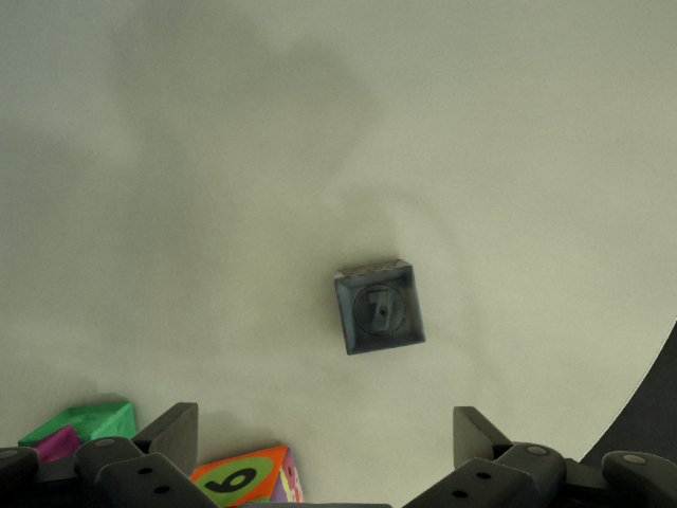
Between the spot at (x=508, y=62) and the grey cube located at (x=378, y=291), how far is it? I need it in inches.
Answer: 8.3 inches
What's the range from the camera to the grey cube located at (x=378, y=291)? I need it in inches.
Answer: 11.3 inches
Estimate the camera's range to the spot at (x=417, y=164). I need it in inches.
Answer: 13.1 inches
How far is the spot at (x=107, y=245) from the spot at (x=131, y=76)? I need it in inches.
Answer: 5.3 inches
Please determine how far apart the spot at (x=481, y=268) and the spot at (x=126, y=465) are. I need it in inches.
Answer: 12.0 inches
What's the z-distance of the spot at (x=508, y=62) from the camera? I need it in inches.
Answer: 12.9 inches
